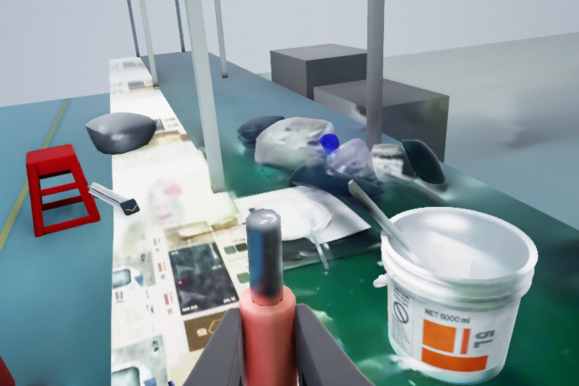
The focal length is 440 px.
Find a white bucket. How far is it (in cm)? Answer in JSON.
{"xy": [486, 267], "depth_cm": 75.4}
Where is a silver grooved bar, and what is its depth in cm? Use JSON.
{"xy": [109, 195], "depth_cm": 135.2}
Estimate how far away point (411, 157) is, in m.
1.335
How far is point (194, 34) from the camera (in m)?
1.208
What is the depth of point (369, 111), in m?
1.443
